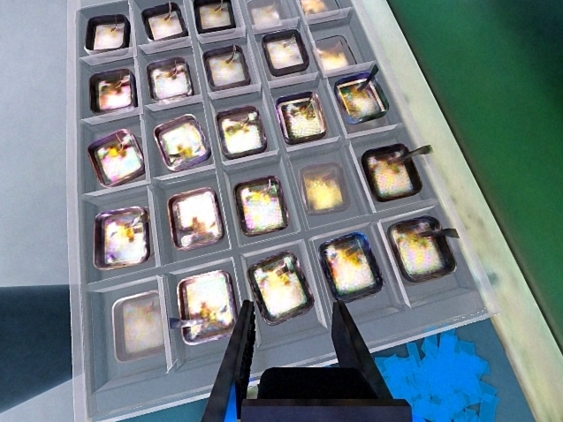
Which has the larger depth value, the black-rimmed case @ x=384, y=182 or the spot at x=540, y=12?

The spot at x=540, y=12

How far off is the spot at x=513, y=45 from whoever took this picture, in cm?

About 25.8 centimeters

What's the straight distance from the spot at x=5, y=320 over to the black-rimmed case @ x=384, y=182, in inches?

About 19.0 inches

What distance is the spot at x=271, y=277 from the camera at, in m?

About 0.180 meters

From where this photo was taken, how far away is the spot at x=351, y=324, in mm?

About 124 millimeters

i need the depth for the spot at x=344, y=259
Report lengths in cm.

About 18.3 centimeters

